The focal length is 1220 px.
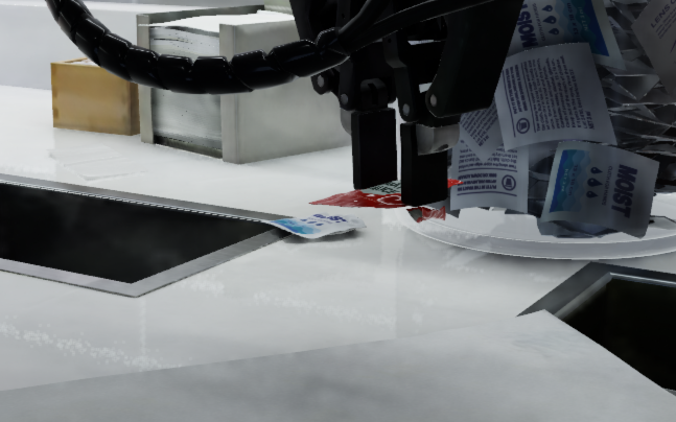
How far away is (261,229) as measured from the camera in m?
0.797

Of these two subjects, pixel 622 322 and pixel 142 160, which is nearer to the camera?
pixel 622 322

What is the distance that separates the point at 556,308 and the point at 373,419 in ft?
0.559

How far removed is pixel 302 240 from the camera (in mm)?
751

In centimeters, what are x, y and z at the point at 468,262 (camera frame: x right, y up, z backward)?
(7.5, -3.0, -70.5)

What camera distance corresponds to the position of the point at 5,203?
2.995ft

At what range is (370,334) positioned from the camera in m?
0.584

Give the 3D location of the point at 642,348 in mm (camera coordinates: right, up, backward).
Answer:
(169, -76, -679)

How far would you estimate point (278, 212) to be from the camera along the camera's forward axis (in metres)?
0.821

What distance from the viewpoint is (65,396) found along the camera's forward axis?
0.506m

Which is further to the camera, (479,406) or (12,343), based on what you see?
(12,343)

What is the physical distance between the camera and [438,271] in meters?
0.688

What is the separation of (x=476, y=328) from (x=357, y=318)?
0.062 m

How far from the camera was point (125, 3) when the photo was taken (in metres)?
1.313

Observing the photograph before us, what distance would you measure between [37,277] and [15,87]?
78.0cm

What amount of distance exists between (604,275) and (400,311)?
131 mm

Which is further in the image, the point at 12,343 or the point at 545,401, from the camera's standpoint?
the point at 12,343
